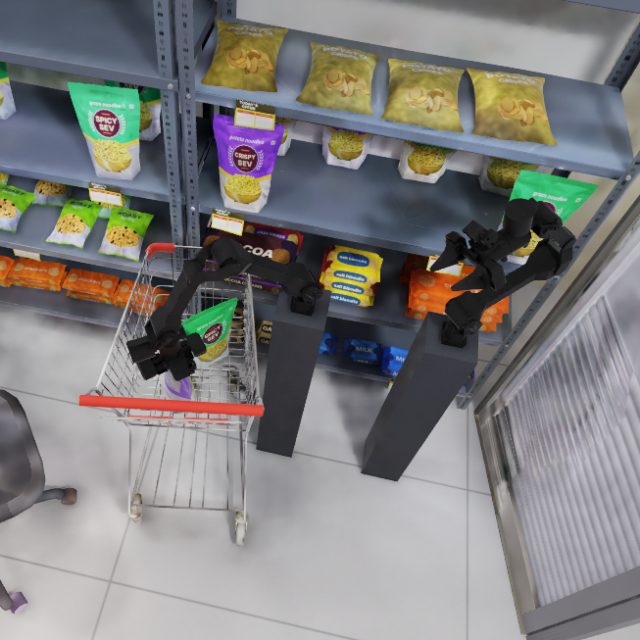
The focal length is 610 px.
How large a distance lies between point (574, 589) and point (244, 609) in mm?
1024

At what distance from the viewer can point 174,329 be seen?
145.6 centimetres

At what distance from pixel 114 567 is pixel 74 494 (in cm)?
29.5

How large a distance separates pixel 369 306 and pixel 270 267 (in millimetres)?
793

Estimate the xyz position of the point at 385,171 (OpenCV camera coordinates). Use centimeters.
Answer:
(20.6, -48.1, 204.6)

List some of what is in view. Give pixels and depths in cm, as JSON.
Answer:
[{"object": "gold crisp bag", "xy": [340, 78], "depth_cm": 159.8}, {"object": "wire shopping cart", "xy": [224, 408], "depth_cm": 134.8}, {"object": "purple snack bag", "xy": [245, 164], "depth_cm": 172.0}]

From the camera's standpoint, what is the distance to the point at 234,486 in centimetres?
222.7

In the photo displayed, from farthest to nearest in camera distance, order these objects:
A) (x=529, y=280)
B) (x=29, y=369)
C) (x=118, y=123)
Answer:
(x=29, y=369) > (x=118, y=123) > (x=529, y=280)

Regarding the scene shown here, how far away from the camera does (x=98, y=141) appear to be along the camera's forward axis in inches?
68.77

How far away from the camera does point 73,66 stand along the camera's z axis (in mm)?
1523

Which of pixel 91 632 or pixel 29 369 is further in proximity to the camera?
pixel 29 369

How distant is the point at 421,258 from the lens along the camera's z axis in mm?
2241

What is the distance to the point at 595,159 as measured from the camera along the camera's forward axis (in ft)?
5.23

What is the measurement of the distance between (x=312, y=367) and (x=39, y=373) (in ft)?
4.12

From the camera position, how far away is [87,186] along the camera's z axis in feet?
6.04

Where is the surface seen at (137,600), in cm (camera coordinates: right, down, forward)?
(-60.8, 93.3, 194.8)

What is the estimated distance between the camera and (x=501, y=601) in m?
2.14

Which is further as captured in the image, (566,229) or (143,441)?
(143,441)
